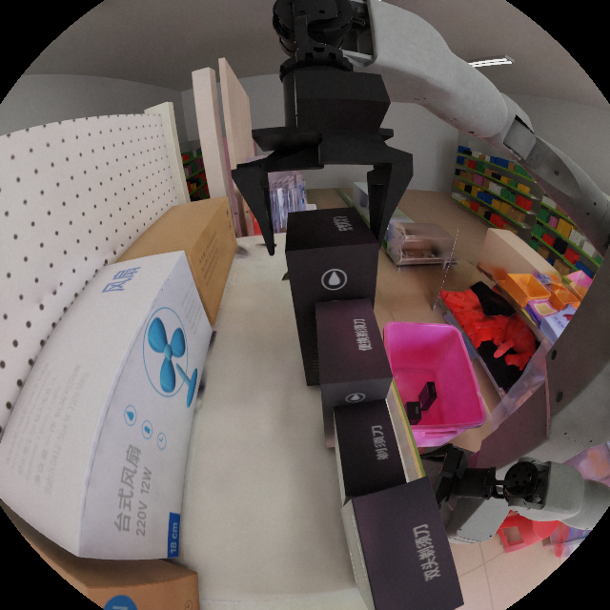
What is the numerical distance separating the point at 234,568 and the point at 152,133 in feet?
2.106

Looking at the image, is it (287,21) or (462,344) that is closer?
(287,21)

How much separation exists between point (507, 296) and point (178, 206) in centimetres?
177.2

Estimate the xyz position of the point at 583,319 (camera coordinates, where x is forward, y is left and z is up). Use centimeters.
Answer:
(27.5, -55.3, -2.9)

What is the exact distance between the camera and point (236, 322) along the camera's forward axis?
0.359 meters

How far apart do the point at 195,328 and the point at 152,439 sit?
152 millimetres

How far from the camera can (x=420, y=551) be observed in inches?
2.50

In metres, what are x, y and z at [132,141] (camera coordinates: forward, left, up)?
(0.289, 0.289, 0.275)

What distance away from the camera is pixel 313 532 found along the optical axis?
152 mm

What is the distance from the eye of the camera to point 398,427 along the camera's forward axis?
218mm

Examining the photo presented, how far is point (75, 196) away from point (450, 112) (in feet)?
1.545

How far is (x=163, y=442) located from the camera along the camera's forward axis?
6.86 inches

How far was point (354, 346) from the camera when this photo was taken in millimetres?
156

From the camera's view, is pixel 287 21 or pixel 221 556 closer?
pixel 287 21

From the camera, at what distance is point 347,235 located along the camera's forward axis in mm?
176

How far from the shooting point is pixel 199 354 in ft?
0.950

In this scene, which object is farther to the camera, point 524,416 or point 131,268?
point 524,416
